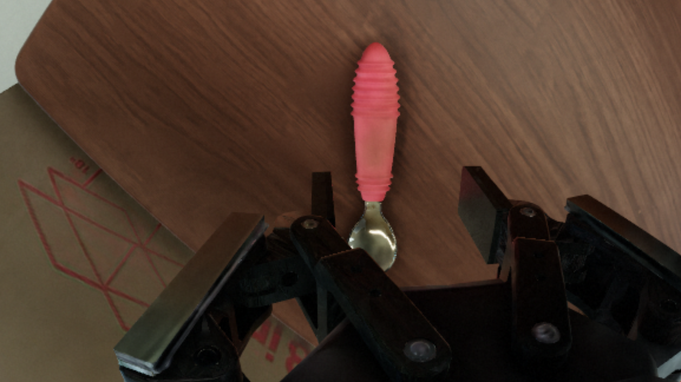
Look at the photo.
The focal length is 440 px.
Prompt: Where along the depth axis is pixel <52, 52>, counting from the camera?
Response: About 217 millimetres.

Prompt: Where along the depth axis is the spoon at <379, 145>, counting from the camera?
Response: About 213 millimetres.

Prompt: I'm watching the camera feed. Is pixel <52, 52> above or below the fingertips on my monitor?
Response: Above.

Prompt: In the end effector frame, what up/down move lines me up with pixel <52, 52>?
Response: Up: 49 millimetres.

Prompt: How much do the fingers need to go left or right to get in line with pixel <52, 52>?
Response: Left: 181 millimetres.

